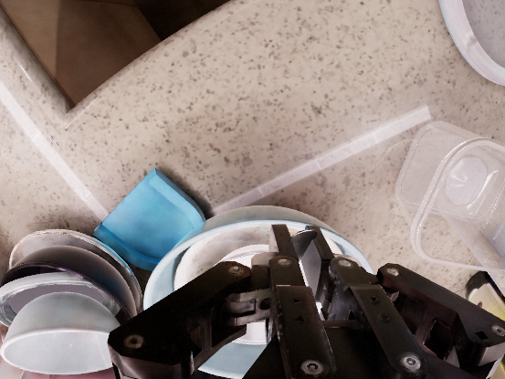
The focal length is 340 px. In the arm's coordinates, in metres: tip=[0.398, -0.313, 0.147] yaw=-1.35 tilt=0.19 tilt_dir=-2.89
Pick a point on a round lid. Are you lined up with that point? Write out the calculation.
Round lid: at (501, 15)
Going straight down, the gripper lands at: (265, 137)
Error right in the picture ≈ 0.222 m
Error up in the picture ≈ 0.160 m
Picture right, in the arm's axes = (cos(yaw), sin(yaw)) = (cos(-1.35), sin(-1.35)) = (0.219, -0.976)
Picture up, in the arm's axes = (-sin(yaw), cos(yaw)) = (0.976, 0.219)
Move = error right × picture right + error up × picture up = 0.222 × (0.219, -0.976) + 0.160 × (0.976, 0.219) = (0.205, -0.182) m
New position = tip + move = (0.398, -0.313) + (0.205, -0.182) = (0.603, -0.495) m
Length of the move = √(0.205² + (-0.182)²) = 0.274 m
Lined up (within 0.02 m)? 0.274 ≥ 0.02, so no
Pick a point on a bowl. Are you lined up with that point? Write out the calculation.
Bowl: at (68, 345)
Going straight down, the gripper lands at: (265, 137)
Error right in the picture ≈ -0.231 m
Error up in the picture ≈ -0.239 m
Picture right, in the arm's axes = (cos(yaw), sin(yaw)) = (cos(-1.35), sin(-1.35)) = (0.219, -0.976)
Picture up, in the arm's axes = (-sin(yaw), cos(yaw)) = (0.976, 0.219)
Move = error right × picture right + error up × picture up = -0.231 × (0.219, -0.976) + (-0.239) × (0.976, 0.219) = (-0.284, 0.173) m
New position = tip + move = (0.398, -0.313) + (-0.284, 0.173) = (0.114, -0.140) m
Length of the move = √((-0.284)² + 0.173²) = 0.333 m
Lined up (within 0.02 m)? 0.333 ≥ 0.02, so no
